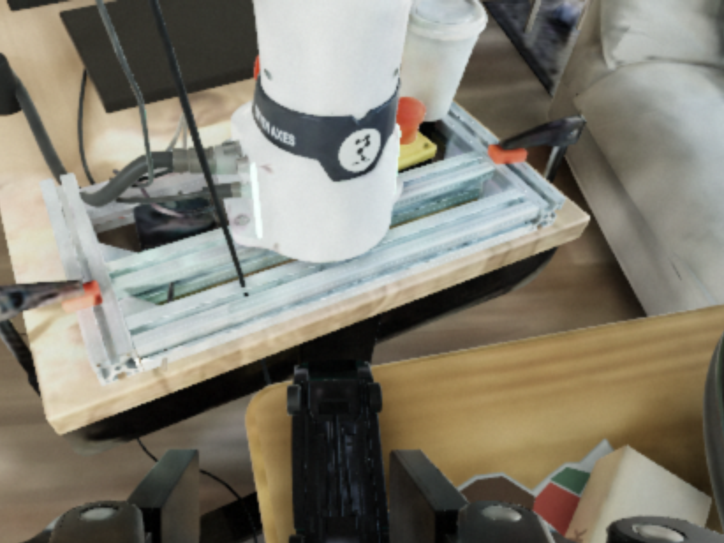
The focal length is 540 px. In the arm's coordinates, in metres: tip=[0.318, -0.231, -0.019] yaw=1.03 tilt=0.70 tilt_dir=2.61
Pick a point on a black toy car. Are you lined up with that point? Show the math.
Black toy car: pixel (333, 416)
Going straight down, the gripper lands at: (294, 518)
Error right in the picture ≈ 0.012 m
Error up in the picture ≈ 0.027 m
Picture right, in the arm's axes = (cos(yaw), sin(yaw)) = (cos(1.03), sin(1.03)) = (0.515, 0.857)
Picture up, in the arm's axes = (-sin(yaw), cos(yaw)) = (-0.857, 0.515)
Move = error right × picture right + error up × picture up = 0.012 × (0.515, 0.857) + 0.027 × (-0.857, 0.515) = (-0.017, 0.024) m
New position = tip + move = (0.318, -0.231) + (-0.017, 0.024) = (0.301, -0.207) m
Distance to move = √((-0.017)² + 0.024²) = 0.029 m
Lined up (within 0.02 m)? 0.029 ≥ 0.02, so no
